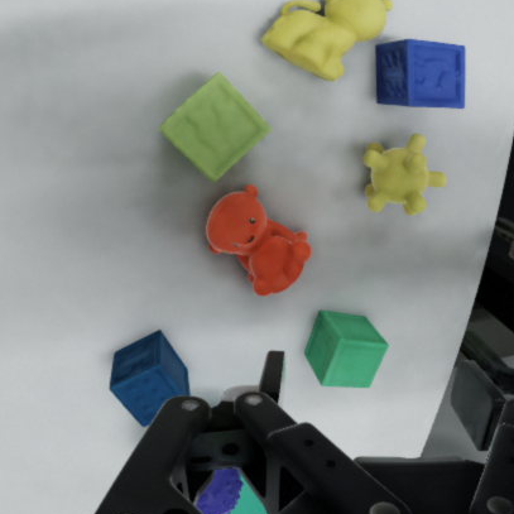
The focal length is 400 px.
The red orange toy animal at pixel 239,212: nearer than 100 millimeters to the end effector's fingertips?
No.

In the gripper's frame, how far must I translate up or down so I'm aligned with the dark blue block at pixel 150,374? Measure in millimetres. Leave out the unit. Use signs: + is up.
-72

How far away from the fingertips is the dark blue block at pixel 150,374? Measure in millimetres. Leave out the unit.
214

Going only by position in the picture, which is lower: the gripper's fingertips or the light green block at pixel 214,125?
The gripper's fingertips.

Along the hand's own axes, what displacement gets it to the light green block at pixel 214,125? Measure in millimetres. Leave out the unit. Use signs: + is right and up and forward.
(-87, +116, +107)

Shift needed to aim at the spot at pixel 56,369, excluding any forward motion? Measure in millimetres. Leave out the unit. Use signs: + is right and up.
(-275, -84)

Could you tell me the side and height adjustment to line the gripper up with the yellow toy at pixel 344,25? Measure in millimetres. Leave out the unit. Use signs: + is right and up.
(-1, +196)

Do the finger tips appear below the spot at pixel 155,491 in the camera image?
No.

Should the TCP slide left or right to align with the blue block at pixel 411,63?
right

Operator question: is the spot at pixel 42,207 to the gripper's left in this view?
Yes.

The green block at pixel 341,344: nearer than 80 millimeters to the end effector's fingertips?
No.

